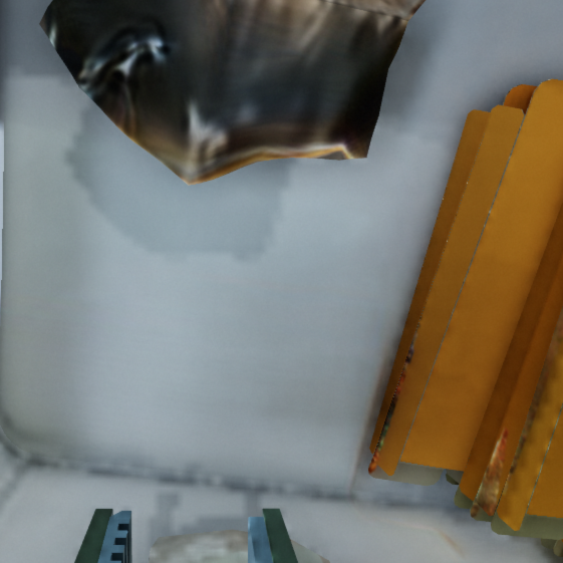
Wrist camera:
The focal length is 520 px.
Question: Which has the lower depth value, the spot at (398, 470) or the dark brown rock at (244, 67)?
Answer: dark brown rock at (244, 67)

Question: How far away from the viewer does the spot at (405, 241) sit? Give it in cm. Just the number.
Answer: 17.1

Question: what is distance between the spot at (121, 281) and the dark brown rock at (244, 67)
Give it in cm. Just the number.
Answer: 9.6

Question: The spot at (405, 241) is how far from the spot at (406, 141)? Give it in cm. Just the number.
Answer: 3.2

Question: From where this photo was taken, how far away is the spot at (121, 281)? Give it in cm. Just the number.
Answer: 16.3

Question: What's the z-distance of the spot at (201, 289) from the camera? Give it in cm. Just the number.
Answer: 16.8

Question: So how far away from us is the spot at (116, 496) in this picture? Give it in cm. Just the number.
Answer: 18.5

Question: How far into the scene is the spot at (82, 436), counting from the camera? Give it in cm. Just the number.
Answer: 18.5

